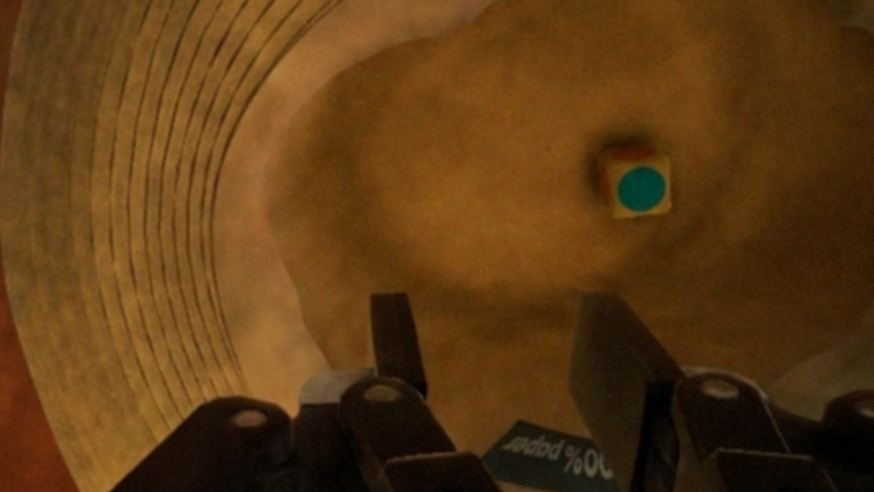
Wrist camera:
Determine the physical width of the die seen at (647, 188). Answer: 2.4 centimeters.
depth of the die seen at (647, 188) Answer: 30.4 centimeters.
